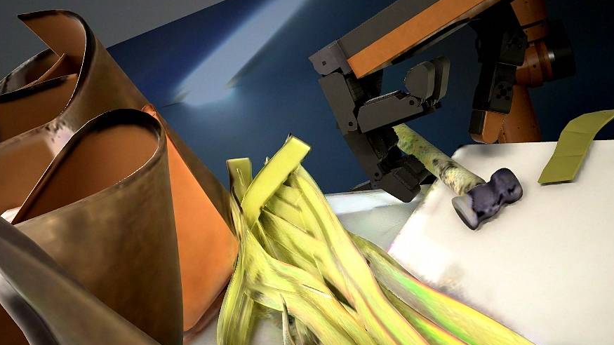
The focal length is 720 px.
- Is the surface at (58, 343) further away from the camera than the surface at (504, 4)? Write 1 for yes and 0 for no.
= 0
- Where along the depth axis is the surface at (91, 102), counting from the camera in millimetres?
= 565
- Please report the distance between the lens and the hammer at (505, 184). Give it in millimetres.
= 606
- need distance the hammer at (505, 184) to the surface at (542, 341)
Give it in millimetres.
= 158
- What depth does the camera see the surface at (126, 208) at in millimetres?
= 377
